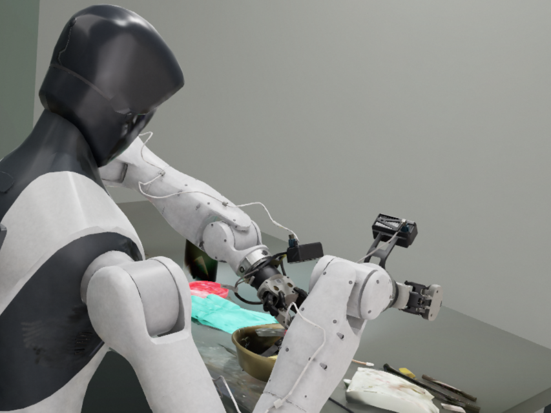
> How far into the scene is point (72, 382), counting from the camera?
136 centimetres
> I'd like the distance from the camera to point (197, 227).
169 centimetres
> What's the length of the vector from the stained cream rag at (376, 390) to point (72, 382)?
60 centimetres
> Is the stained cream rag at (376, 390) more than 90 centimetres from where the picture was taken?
yes
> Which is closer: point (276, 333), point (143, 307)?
point (143, 307)
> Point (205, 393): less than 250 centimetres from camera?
yes
